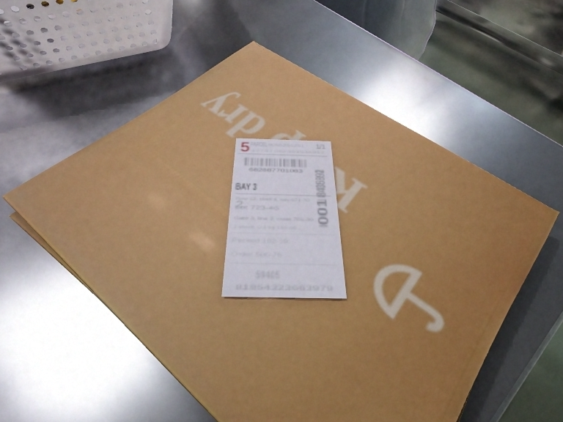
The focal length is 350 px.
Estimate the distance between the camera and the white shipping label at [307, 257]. 230 mm
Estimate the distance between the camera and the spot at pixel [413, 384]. 194 mm
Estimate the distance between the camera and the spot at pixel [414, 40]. 914 mm
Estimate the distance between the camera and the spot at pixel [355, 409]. 186 mm
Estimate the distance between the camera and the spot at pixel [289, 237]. 237 mm
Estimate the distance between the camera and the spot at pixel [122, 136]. 280 mm
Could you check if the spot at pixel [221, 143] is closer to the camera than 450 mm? Yes
